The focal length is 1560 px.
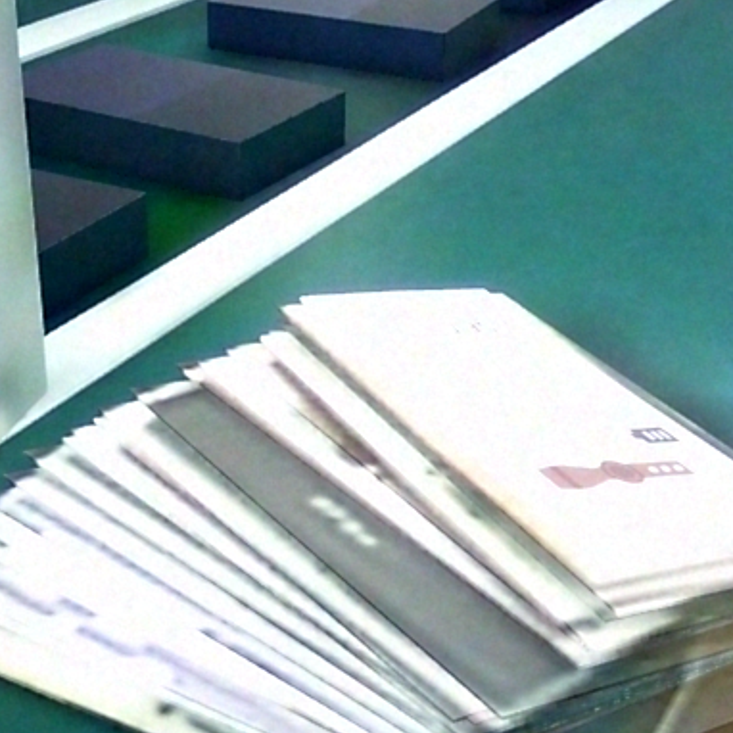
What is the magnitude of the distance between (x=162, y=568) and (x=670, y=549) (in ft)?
0.511

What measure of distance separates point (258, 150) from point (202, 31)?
0.323 metres

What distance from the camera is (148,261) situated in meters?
0.738

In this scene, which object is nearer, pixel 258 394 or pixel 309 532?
pixel 309 532

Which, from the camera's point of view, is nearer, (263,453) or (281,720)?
(281,720)

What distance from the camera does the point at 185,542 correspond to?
49.6cm

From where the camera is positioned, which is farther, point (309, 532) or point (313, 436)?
point (313, 436)

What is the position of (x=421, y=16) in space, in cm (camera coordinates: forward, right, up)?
(102.7, 3.6, 22.9)

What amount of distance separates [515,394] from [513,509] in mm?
60

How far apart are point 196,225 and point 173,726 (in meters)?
0.387

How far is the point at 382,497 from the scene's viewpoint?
49.3 centimetres

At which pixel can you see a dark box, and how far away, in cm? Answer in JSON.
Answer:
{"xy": [453, 18], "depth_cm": 102.5}

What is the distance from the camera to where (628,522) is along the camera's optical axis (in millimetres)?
466

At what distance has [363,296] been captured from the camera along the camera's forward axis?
1.867ft

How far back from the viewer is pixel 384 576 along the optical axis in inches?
18.53

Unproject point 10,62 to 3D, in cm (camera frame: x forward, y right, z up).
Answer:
(54.1, -12.3, 10.5)

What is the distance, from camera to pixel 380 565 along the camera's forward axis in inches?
18.72

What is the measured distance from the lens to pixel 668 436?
0.508 m
